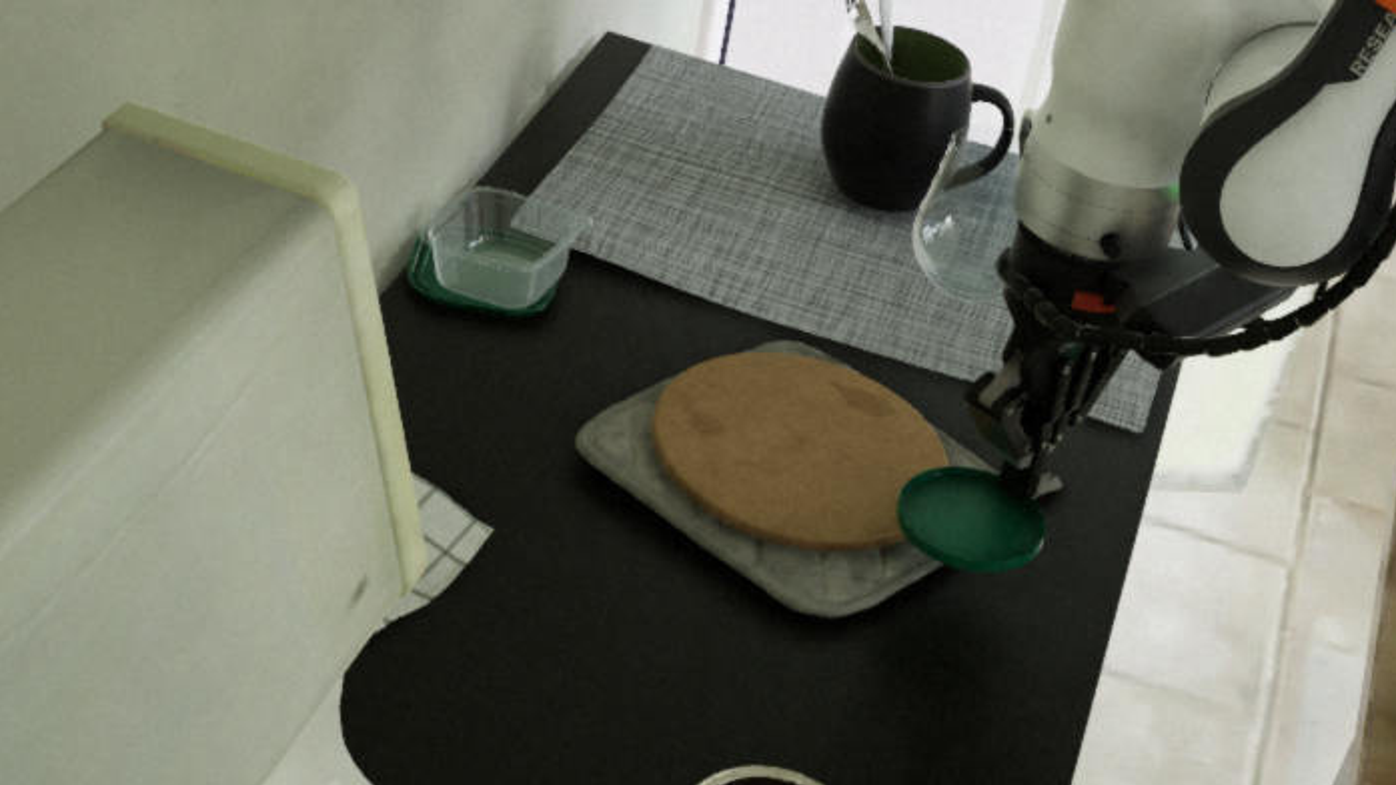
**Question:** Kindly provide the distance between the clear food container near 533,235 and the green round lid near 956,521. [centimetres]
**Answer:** 38

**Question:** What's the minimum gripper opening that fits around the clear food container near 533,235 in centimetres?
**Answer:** 9

